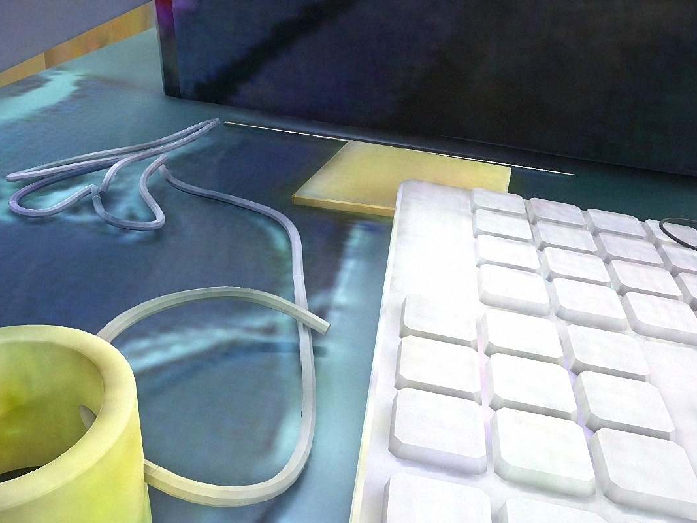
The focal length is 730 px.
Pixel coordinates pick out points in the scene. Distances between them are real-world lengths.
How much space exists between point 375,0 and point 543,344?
211 millimetres

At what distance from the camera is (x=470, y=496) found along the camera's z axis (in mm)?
117

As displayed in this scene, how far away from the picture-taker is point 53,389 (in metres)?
0.133

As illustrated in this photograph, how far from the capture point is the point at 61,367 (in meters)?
0.131

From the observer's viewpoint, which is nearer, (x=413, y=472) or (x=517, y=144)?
(x=413, y=472)

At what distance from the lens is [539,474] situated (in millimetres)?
125

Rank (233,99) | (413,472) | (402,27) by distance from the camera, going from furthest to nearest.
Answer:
(233,99) → (402,27) → (413,472)

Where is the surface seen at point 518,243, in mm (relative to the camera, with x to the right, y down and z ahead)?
(48, -5, 207)

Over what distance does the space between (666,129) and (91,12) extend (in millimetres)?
239

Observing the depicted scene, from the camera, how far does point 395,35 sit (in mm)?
328

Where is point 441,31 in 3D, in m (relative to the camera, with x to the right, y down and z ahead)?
(0.041, -0.100, 0.321)

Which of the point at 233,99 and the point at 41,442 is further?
the point at 233,99

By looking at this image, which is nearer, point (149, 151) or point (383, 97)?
point (149, 151)

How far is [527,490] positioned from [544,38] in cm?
23.2

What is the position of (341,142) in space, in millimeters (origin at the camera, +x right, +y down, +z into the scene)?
(-3, -54, 329)

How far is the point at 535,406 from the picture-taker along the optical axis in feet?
0.465

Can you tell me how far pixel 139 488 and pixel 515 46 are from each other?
255mm

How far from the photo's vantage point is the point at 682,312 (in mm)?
186

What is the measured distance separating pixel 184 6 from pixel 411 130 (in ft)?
0.403

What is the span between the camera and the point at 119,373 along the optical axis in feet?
0.401

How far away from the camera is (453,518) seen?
0.369ft

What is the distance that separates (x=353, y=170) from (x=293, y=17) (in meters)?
0.093

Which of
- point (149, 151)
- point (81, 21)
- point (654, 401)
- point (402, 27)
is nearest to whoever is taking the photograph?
point (654, 401)
